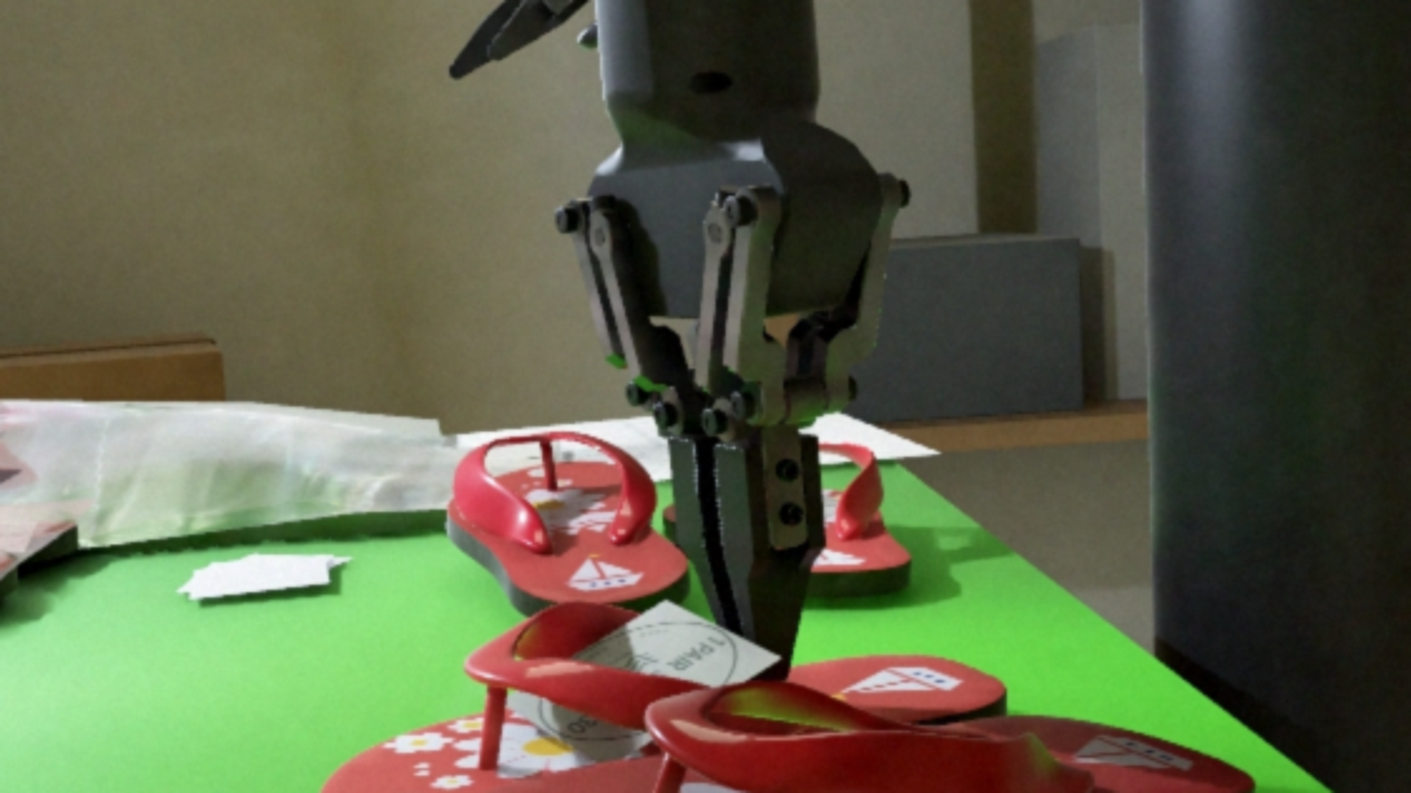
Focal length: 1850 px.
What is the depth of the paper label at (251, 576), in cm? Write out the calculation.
Physical size: about 5.0 cm
Opposite edges: (191, 584), (326, 568)
Size in the image = sqrt((326 - 191)^2 + (584 - 568)^2) = 136 px
Distance = focal length * physical size / size in the image = 1850 * 5.0 / 136 = 68.0 cm
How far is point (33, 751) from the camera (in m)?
0.49
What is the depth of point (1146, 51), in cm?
60.0
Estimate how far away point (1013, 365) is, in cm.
179.4
